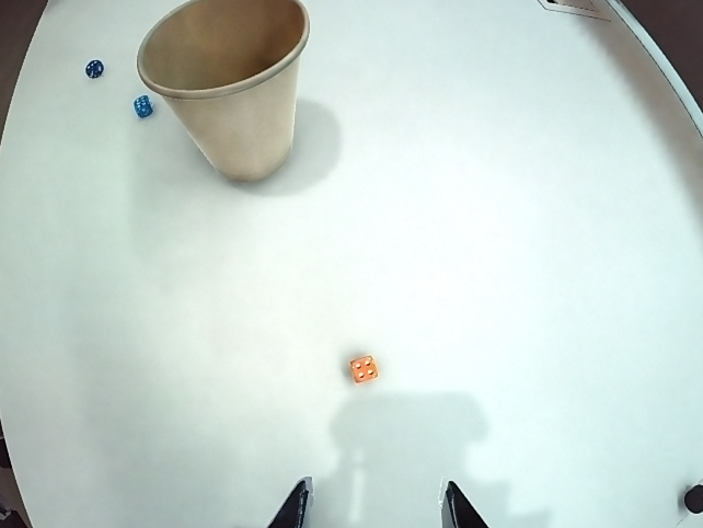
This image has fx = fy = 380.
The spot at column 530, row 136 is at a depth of 10 inches.
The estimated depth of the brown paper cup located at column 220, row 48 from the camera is 7 inches.
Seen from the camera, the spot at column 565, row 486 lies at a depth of 7 inches.
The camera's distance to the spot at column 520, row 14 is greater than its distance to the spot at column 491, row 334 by 4 inches.
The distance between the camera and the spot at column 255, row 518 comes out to 6 inches.
